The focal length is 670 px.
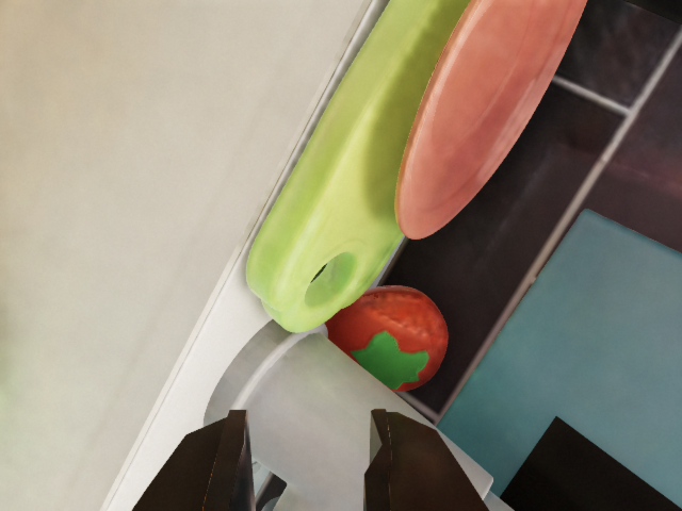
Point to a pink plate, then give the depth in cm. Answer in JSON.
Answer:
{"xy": [436, 171], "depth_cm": 19.0}

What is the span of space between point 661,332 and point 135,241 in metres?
0.146

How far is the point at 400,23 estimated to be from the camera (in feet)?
0.476

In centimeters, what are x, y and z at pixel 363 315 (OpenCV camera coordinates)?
(0.8, 2.0, 22.4)

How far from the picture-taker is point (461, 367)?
252mm

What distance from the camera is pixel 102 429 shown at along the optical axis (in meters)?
0.171

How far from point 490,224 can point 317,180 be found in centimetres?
11.5

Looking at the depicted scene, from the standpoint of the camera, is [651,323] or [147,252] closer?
[147,252]

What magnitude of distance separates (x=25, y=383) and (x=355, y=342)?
101 mm

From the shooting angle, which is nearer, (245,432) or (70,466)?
(245,432)

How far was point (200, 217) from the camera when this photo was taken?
0.159 meters

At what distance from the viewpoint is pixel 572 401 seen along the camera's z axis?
20.1cm

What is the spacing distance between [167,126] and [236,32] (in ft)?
0.092

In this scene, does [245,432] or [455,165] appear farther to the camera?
[455,165]

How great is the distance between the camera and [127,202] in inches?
6.61

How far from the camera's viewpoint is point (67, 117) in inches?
6.91

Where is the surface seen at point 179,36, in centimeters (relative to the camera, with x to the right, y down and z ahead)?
(-3.9, -5.3, 16.2)

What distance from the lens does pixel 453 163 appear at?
0.654 ft
